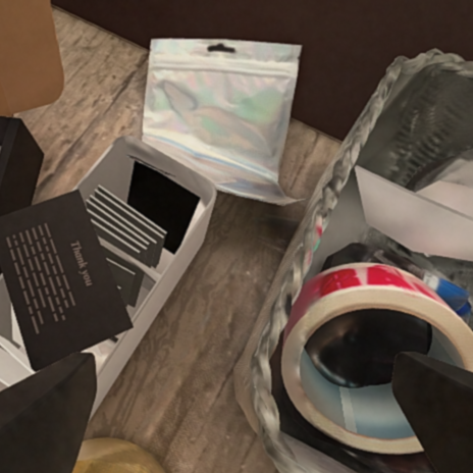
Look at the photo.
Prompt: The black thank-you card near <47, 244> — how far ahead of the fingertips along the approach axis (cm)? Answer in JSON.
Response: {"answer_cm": 11.4}

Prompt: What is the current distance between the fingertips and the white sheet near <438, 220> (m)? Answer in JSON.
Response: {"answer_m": 0.150}

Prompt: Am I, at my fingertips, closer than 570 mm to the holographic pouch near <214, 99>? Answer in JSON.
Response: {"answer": true}

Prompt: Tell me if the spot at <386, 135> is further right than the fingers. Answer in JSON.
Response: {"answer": true}

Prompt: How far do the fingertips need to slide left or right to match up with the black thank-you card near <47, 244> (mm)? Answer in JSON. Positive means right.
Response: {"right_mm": -97}

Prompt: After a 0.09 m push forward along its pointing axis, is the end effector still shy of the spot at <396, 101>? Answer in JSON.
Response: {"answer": true}

